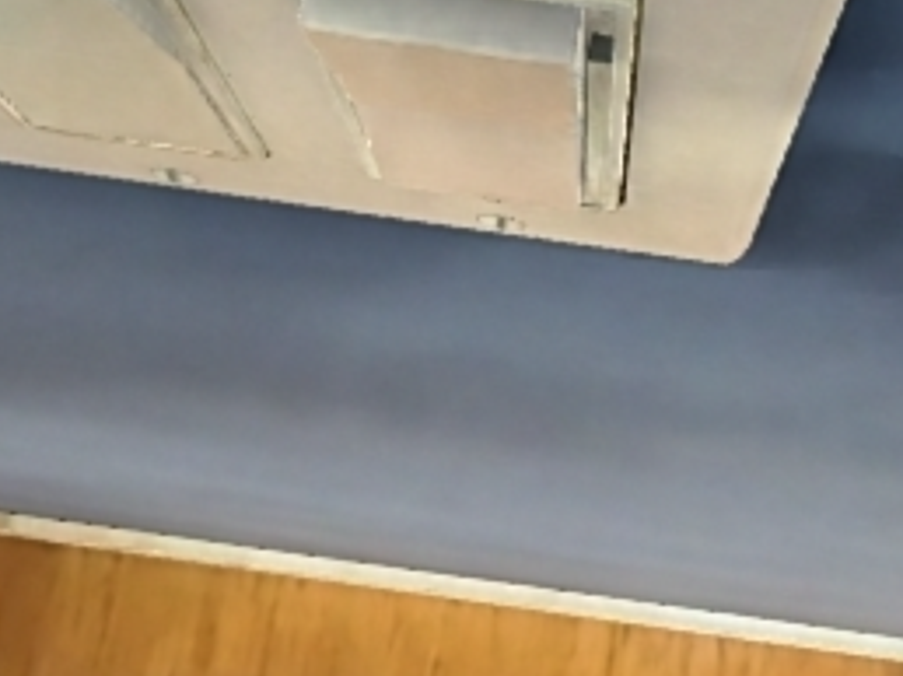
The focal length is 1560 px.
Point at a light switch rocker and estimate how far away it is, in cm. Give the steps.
Location: (453, 89)
Edges: (336, 75), (580, 109)
Size in pixels = sqrt((580 - 336)^2 + (109 - 75)^2) = 246 px
Actual size ≈ 2.5 cm
Distance from the camera = focal length * actual size / size in pixels = 1560 * 2.5 / 246 = 15.9 cm
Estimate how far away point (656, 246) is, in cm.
21.7
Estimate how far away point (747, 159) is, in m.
0.176
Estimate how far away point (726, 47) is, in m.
0.147
